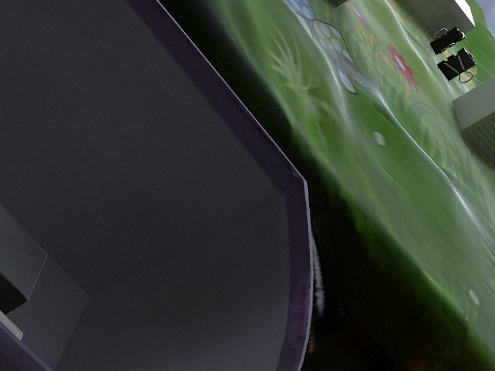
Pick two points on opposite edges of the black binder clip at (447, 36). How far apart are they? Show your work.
Actual size ≈ 2.6 cm
Endpoints: (431, 46), (459, 29)
Apparent size = √((459 − 431)² + (46 − 29)²) = 33 px
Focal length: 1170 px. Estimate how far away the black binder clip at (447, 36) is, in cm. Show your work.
Distance = focal length × actual size ÷ apparent size = 1170 × 2.6 ÷ 33 = 92.2 cm
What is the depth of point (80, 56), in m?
0.550
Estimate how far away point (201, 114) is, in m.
0.556
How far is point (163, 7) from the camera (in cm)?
53.7
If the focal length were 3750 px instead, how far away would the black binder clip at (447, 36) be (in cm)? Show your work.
Distance = focal length × actual size ÷ apparent size = 3750 × 2.6 ÷ 33 = 295.5 cm
